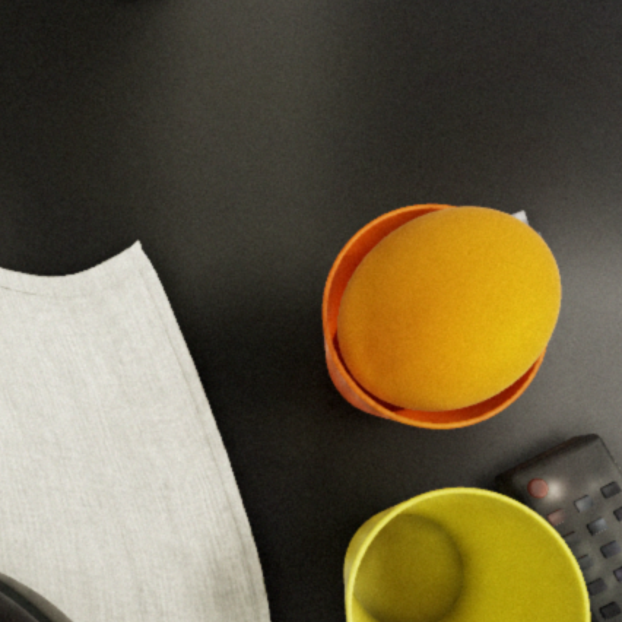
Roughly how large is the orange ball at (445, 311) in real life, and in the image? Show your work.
True size ~ 6.9 cm
Edge pixels: (352, 374), (546, 245)
Apparent size = sqrt((546 - 352)**2 + (374 - 245)**2) = 233 px
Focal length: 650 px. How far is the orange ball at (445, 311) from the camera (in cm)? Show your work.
Depth = focal length * true size / apparent size = 650 * 6.9 / 233 = 19.2 cm
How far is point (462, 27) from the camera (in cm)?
32.8
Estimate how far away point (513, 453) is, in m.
0.30
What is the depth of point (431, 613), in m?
0.29
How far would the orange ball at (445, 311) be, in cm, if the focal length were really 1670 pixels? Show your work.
Depth = focal length * true size / apparent size = 1670 * 6.9 / 233 = 49.5 cm
